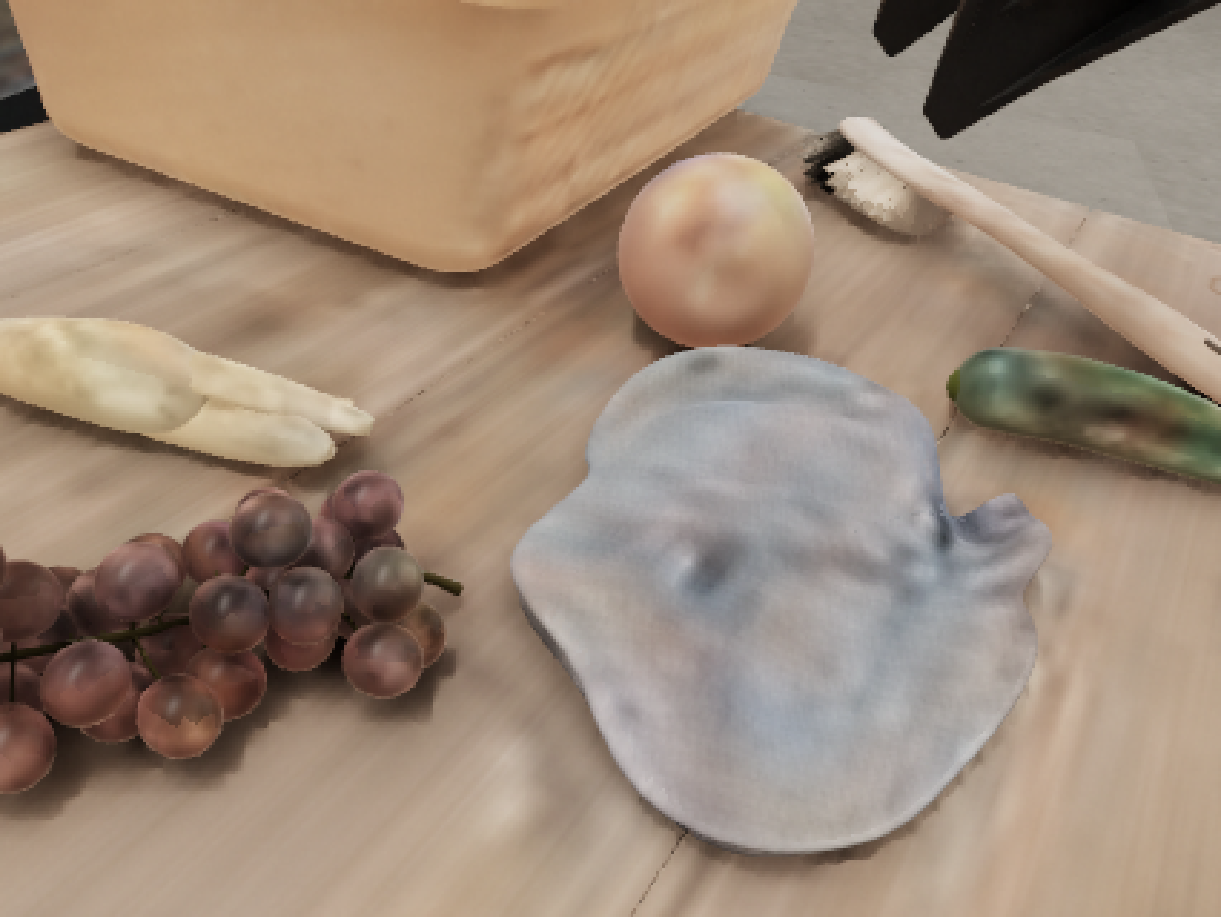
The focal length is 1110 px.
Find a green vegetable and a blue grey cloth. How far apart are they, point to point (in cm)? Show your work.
Green vegetable: pixel (1084, 399), depth: about 37.0 cm
Blue grey cloth: pixel (746, 663), depth: about 27.2 cm
Gap in the image plane: about 15.3 cm
Depth gap = 37.0 - 27.2 = 9.8 cm
Straight-line distance = sqrt(gap in the image plane^2 + depth gap^2) = sqrt(15.3^2 + 9.8^2) = 18.2 cm
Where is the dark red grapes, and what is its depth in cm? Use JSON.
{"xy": [282, 588], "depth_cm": 25.0}
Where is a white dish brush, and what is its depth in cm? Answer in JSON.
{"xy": [861, 147], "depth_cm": 53.8}
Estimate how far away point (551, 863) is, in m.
0.233
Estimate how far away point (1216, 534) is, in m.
0.352
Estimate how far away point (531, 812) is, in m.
0.243
